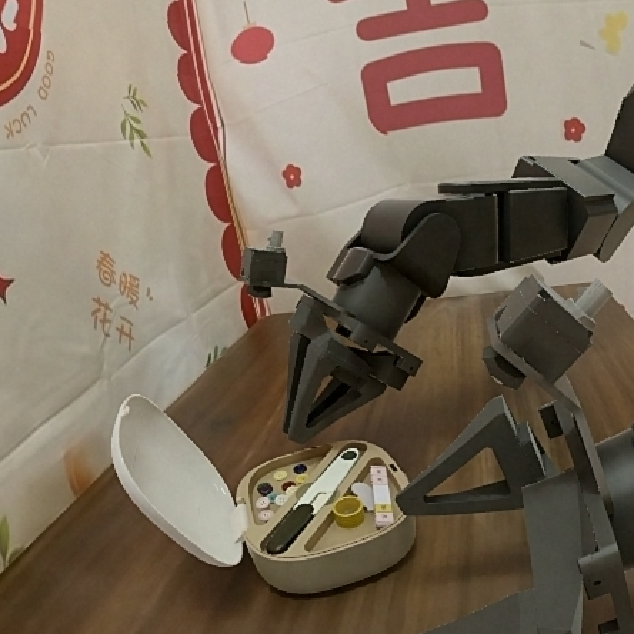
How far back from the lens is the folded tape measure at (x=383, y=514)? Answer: 28.4 centimeters.
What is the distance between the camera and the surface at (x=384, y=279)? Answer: 33.2 centimeters.
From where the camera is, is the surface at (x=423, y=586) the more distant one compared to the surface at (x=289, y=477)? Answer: No.
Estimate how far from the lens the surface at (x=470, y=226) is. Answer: 34.8 centimeters.
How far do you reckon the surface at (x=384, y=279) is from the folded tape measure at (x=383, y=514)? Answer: 16.1 centimeters.
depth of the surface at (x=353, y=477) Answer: 32.4 centimeters.
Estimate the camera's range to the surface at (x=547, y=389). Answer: 13.6 centimeters.
